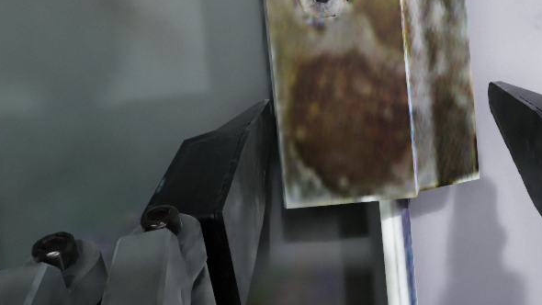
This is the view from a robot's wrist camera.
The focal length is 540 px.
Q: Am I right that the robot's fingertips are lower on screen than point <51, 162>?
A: No.
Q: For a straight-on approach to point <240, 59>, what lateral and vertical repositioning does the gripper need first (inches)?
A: In the plane at right angles to the fingers, the tool must move to align with point <240, 59> by 1.5 inches to the left and 0.2 inches up.
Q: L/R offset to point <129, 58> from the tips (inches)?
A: To line the gripper up with point <129, 58>, it needs to move 2.8 inches to the left.
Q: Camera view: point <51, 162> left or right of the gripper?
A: Point <51, 162> lies to the gripper's left.
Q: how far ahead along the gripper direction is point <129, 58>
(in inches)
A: The axial distance from the jaws to point <129, 58> is 0.7 inches.
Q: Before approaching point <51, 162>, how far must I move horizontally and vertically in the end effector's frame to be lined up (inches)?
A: To center point <51, 162> on the tool axis, the gripper moves 3.7 inches to the left and 0.9 inches down.
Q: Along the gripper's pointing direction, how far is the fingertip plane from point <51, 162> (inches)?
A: In the pointing direction, the distance still to close between the jaws and point <51, 162> is 0.4 inches.
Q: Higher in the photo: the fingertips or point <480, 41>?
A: Point <480, 41> is higher in the photo.
